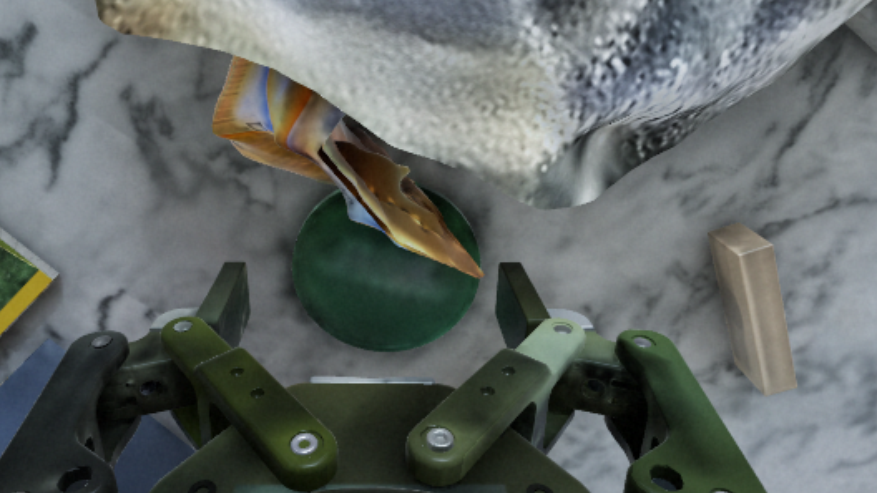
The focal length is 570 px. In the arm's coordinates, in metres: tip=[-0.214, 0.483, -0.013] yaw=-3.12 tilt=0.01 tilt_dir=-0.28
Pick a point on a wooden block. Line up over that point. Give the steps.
Wooden block: pixel (733, 256)
Where the gripper would land: (373, 218)
Offset right in the picture ≈ 0.153 m
Offset up in the picture ≈ -0.011 m
Picture right, in the arm's axes = (cos(yaw), sin(yaw)) = (cos(-3.12), sin(-3.12)) = (-1.000, -0.022)
Picture up, in the arm's axes = (-sin(yaw), cos(yaw)) = (0.022, -1.000)
Move = offset right · picture right + offset up · picture up = 0.153 · (-1.000, -0.022) + (-0.011) · (0.022, -1.000) = (-0.153, 0.008) m
Goal = tip + move = (-0.214, 0.483) + (-0.153, 0.008) = (-0.367, 0.491) m
Distance to move = √((-0.153)² + 0.008²) = 0.153 m
Lined up before the move (within 0.02 m)? 0.153 ≥ 0.02, so no
